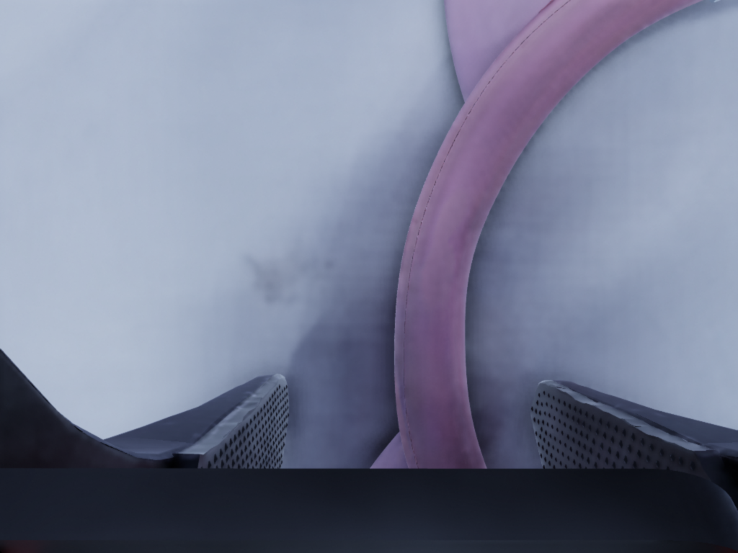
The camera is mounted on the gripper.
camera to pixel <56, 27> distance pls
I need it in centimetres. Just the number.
16.3
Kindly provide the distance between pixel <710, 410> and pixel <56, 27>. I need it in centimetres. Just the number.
17.9
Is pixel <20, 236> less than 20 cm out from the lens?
Yes
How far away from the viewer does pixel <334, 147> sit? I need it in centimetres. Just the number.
16.3
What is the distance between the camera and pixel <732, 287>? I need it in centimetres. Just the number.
16.4
